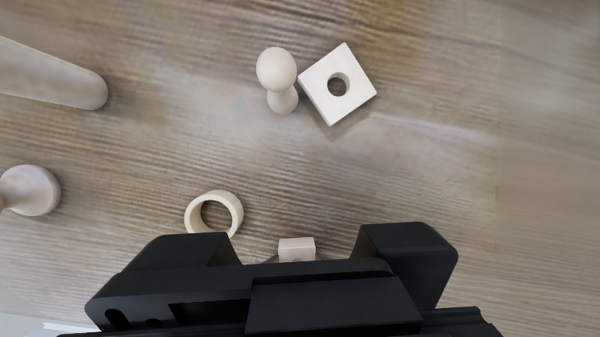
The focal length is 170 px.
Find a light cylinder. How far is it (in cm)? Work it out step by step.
Position in the image: (81, 87)
Endpoints: (40, 100), (57, 57)
Size in pixels = sqrt((57 - 40)**2 + (100 - 57)**2) = 46 px
Real size ~ 2.9 cm
Depth = focal length * real size / size in pixels = 170 * 2.9 / 46 = 10.7 cm
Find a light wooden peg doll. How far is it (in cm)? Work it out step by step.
Position in the image: (276, 63)
Endpoints: (259, 81), (295, 79)
Size in pixels = sqrt((295 - 259)**2 + (81 - 79)**2) = 36 px
Real size ~ 1.8 cm
Depth = focal length * real size / size in pixels = 170 * 1.8 / 36 = 8.5 cm
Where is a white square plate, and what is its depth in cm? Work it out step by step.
Position in the image: (333, 68)
Endpoints: (311, 101), (361, 67)
Size in pixels = sqrt((361 - 311)**2 + (101 - 67)**2) = 60 px
Real size ~ 4.4 cm
Depth = focal length * real size / size in pixels = 170 * 4.4 / 60 = 12.5 cm
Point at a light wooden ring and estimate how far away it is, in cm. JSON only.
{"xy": [194, 225], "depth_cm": 13.6}
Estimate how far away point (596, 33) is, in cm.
14.2
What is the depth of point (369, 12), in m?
0.13
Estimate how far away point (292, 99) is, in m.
0.12
